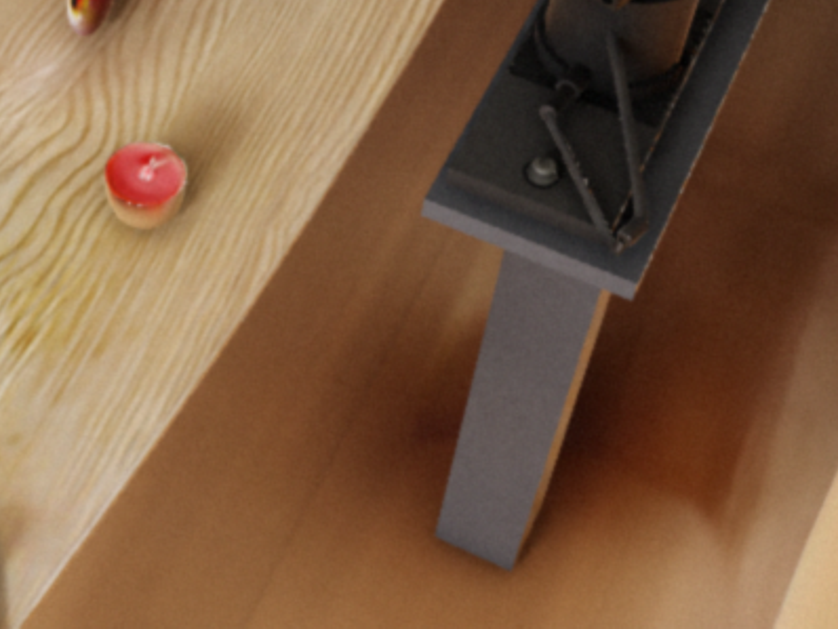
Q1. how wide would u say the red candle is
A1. 0.034 m.

